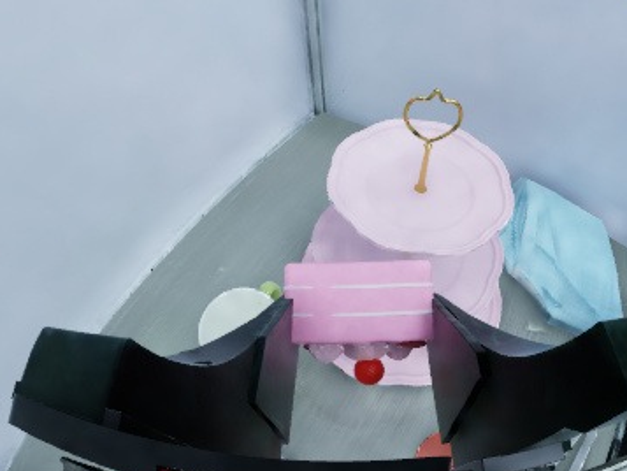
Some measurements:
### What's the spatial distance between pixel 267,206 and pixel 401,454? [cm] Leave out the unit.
40.7

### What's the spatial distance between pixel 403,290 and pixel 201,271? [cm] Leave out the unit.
41.5

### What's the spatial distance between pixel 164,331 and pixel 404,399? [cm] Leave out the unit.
33.3

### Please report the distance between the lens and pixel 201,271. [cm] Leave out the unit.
49.0

